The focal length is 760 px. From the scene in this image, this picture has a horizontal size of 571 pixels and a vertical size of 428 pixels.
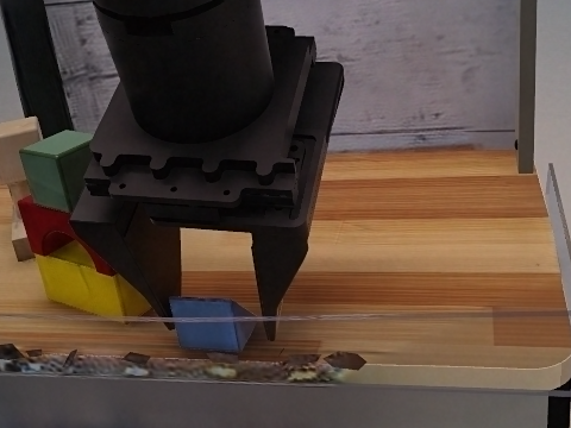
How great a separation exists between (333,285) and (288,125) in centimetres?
12.2

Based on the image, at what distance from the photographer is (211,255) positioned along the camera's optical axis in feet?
1.401

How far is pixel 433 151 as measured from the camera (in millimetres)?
529

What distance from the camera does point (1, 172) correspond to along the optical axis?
450mm

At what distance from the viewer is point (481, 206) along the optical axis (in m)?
0.443

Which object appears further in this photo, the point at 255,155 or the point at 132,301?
the point at 132,301

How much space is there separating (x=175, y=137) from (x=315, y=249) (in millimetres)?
158

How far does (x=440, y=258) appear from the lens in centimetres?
39.3

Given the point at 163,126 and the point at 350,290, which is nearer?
the point at 163,126

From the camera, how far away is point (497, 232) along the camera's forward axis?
0.412 m

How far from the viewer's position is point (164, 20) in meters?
0.249

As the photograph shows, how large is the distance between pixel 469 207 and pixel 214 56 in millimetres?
235

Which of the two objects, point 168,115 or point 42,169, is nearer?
point 168,115

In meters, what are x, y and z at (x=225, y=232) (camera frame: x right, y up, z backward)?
(-0.036, -0.011, -0.451)

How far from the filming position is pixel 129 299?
0.367 metres

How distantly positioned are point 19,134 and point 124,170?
189 mm

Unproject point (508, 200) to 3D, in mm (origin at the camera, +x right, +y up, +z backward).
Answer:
(130, 8, -446)

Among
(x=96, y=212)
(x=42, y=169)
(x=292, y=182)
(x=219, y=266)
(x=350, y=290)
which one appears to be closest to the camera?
(x=292, y=182)

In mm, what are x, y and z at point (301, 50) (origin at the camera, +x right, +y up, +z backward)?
(6, 66, -308)

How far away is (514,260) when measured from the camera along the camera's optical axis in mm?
383

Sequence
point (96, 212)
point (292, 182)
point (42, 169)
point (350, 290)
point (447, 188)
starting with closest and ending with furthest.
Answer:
1. point (292, 182)
2. point (96, 212)
3. point (42, 169)
4. point (350, 290)
5. point (447, 188)

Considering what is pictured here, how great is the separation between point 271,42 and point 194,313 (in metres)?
0.120
